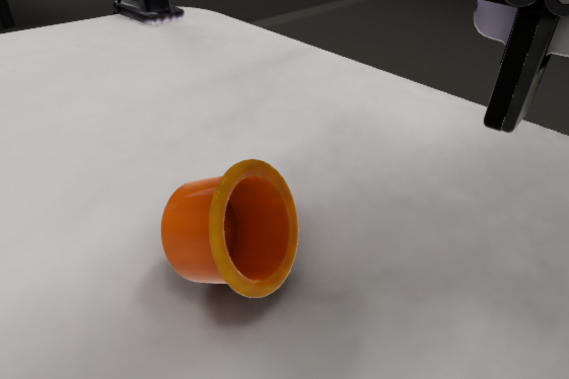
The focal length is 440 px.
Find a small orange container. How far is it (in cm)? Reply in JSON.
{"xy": [199, 219], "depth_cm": 14.9}
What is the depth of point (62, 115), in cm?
26.8
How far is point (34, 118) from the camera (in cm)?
26.2
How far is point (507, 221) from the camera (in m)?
0.240
